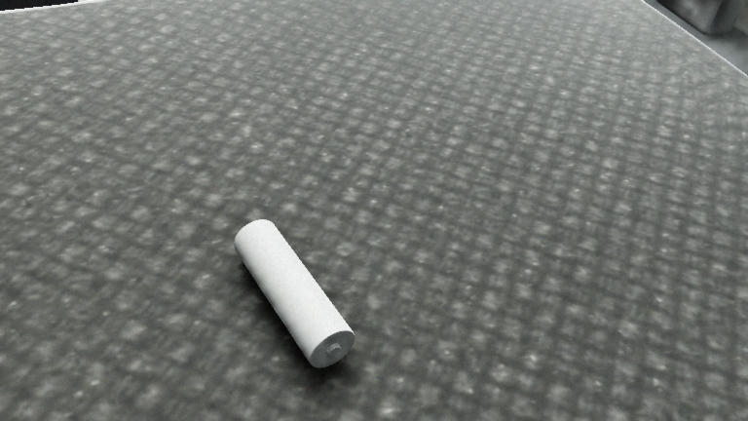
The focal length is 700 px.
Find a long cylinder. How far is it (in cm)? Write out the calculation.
Pixel: (265, 263)
Edges: (272, 306), (313, 278)
Size in the image = sqrt((313 - 272)**2 + (306 - 278)**2) = 50 px
Actual size ~ 1.4 cm
Distance = focal length * actual size / size in the image = 700 * 1.4 / 50 = 19.6 cm
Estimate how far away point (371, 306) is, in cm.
21.7
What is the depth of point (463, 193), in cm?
26.0
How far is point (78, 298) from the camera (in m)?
0.21
